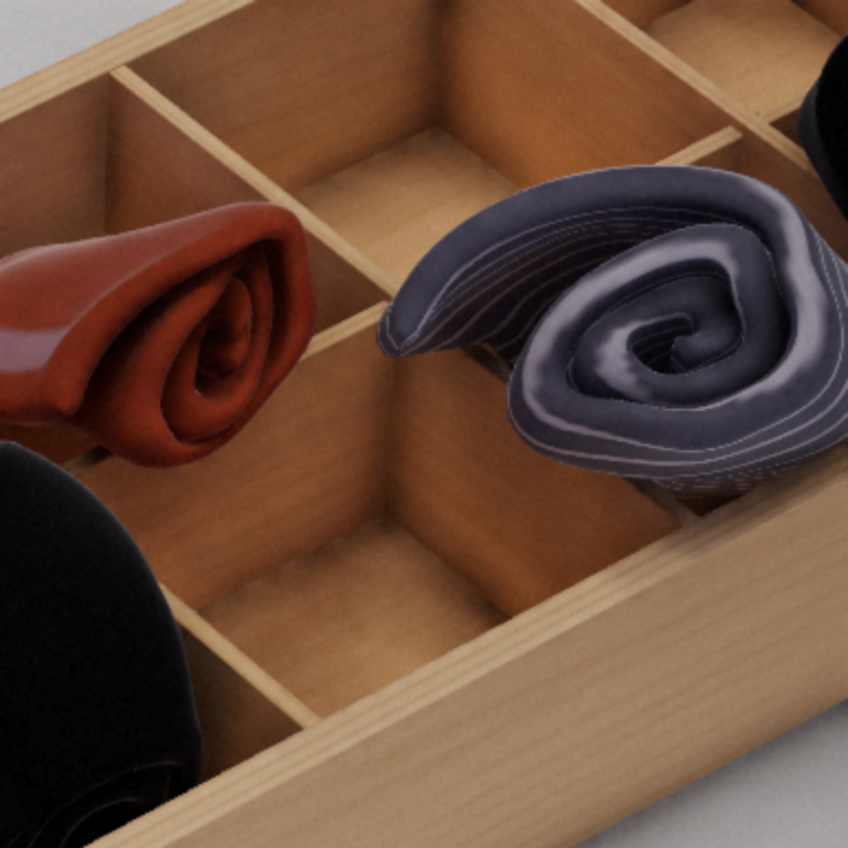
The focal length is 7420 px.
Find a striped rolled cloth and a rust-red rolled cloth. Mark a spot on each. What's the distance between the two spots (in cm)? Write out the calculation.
Striped rolled cloth: pixel (600, 315), depth ≈ 112.2 cm
Rust-red rolled cloth: pixel (141, 313), depth ≈ 114.6 cm
Offset across the image ≈ 6.8 cm
Depth offset = 114.6 - 112.2 = 2.4 cm
Total distance = sqrt(offset across the image^2 + depth offset^2) = sqrt(6.8^2 + 2.4^2) = 7.2 cm
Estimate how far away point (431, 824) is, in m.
1.13
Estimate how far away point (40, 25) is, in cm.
131.7
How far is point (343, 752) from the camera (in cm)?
110.2
